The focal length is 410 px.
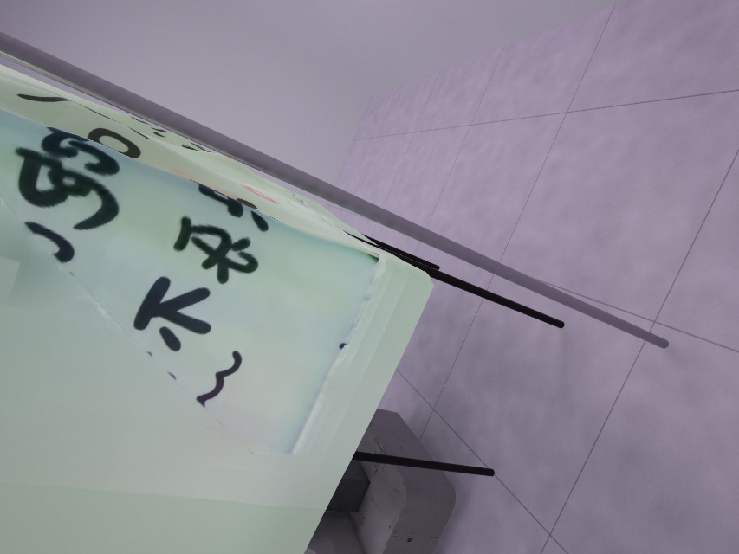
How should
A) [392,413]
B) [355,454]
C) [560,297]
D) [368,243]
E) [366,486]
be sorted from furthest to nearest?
[392,413] → [366,486] → [355,454] → [368,243] → [560,297]

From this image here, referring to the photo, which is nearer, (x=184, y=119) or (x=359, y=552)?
(x=184, y=119)

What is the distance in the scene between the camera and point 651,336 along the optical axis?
891 millimetres

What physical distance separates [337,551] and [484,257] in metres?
1.039

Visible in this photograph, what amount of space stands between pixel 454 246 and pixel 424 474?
0.912m

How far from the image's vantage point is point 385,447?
1.336m

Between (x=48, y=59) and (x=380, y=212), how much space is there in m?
0.389

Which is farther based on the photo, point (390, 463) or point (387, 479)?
point (387, 479)

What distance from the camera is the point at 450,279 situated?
3.264ft

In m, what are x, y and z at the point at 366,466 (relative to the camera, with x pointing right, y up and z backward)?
(-0.008, -0.641, -1.396)

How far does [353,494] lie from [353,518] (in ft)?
0.324

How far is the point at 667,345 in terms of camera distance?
92.2 centimetres

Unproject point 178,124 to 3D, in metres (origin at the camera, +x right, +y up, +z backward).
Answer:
(-0.212, 0.171, -0.470)

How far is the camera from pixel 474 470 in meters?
1.199

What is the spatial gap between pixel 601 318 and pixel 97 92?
888 mm

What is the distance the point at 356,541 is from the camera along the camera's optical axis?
128.2 cm

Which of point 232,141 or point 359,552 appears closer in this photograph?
point 232,141

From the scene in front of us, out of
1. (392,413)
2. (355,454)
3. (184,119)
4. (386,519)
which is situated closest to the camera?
(184,119)

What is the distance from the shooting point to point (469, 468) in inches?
46.97

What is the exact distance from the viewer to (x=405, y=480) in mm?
1196

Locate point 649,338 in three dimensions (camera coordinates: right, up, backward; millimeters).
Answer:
(628, -138, -890)

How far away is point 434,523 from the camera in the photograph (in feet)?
4.032

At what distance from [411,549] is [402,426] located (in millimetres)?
408
